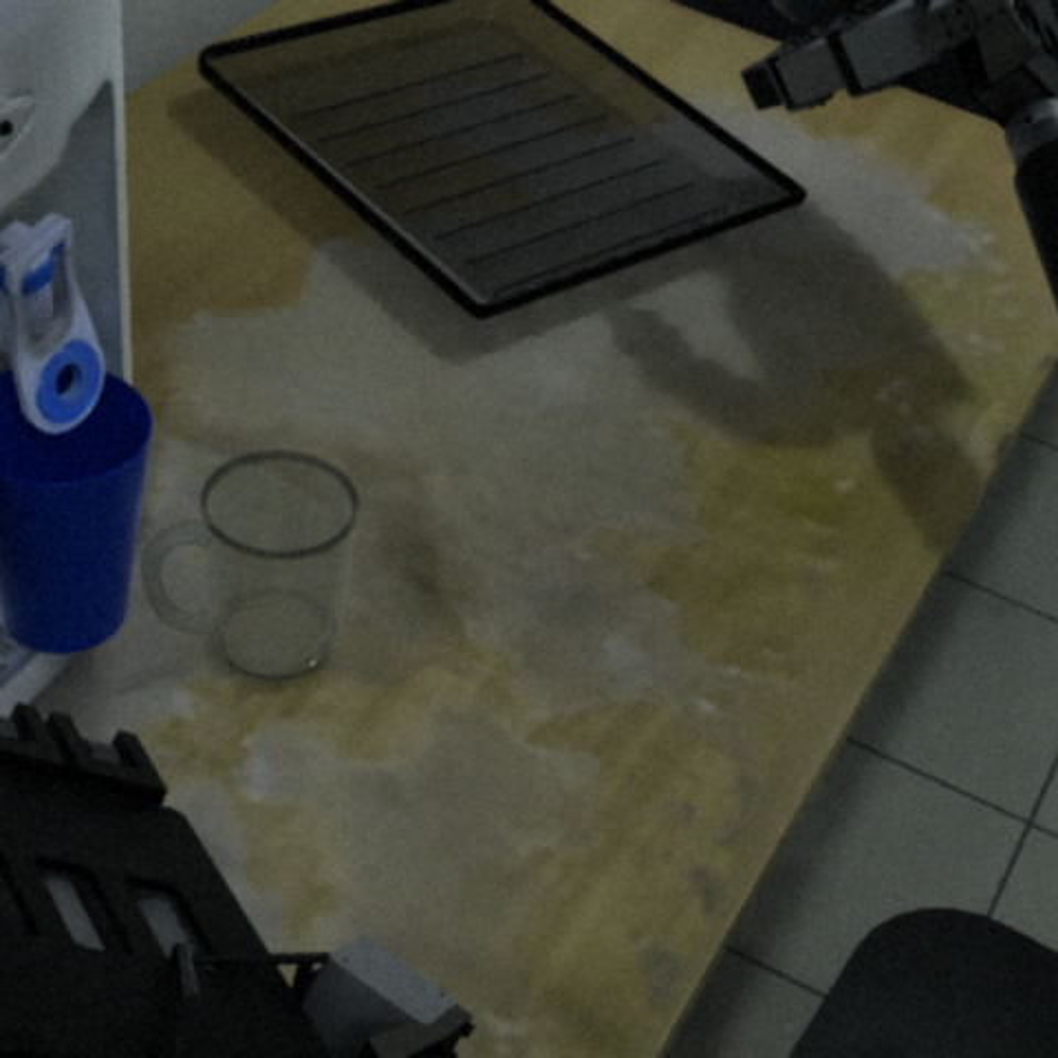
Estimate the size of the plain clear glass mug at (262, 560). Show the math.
True size: about 9.5 cm
Endpoints: (213, 636), (327, 463)
Size in the image = sqrt((327 - 213)^2 + (636 - 463)^2) = 207 px
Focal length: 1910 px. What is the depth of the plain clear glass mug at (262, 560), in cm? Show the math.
Depth = focal length * true size / size in the image = 1910 * 9.5 / 207 = 87.7 cm
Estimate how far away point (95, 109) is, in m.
0.766
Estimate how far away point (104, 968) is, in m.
0.423
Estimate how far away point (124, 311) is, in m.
0.843
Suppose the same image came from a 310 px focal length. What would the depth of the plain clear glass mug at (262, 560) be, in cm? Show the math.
Depth = focal length * true size / size in the image = 310 * 9.5 / 207 = 14.2 cm
